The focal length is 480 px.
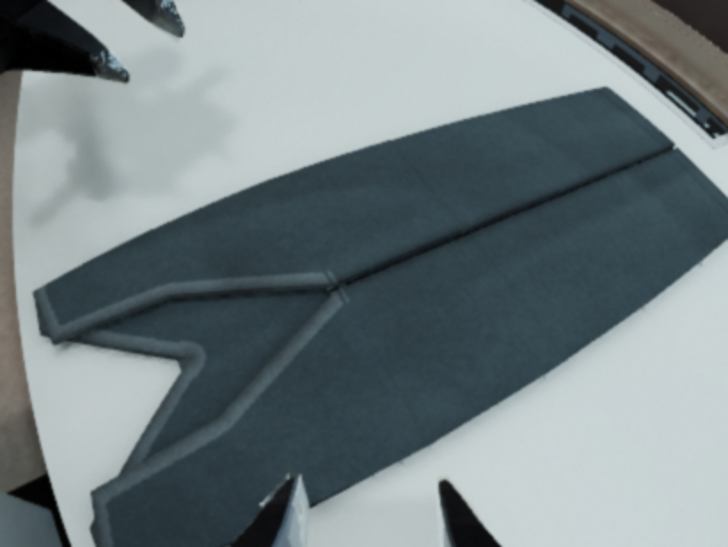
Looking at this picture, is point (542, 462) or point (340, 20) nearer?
point (542, 462)

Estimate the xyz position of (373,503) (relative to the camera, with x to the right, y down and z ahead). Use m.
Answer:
(0.003, 0.092, 0.175)

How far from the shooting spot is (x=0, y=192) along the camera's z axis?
129.9 centimetres

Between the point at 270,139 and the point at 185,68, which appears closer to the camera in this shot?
the point at 270,139

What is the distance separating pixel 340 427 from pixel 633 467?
0.138 meters

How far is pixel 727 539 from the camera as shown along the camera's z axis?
0.519ft

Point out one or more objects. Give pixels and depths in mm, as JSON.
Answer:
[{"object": "dark grey garment", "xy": [402, 348], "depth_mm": 205}]

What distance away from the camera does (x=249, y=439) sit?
0.179 m

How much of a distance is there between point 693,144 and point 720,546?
1.079ft

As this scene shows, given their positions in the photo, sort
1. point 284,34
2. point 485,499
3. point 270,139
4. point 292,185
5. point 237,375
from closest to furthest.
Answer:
1. point 485,499
2. point 237,375
3. point 292,185
4. point 270,139
5. point 284,34

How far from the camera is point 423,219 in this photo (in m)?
0.248

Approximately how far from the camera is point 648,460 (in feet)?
0.605

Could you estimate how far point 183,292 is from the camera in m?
0.217

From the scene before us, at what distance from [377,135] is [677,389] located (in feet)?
0.773

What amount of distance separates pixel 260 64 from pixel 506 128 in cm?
19.7

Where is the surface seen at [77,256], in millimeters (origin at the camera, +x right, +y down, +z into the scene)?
(-164, -13, 239)

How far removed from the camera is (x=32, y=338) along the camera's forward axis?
209mm

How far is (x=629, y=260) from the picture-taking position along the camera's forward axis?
0.793 ft
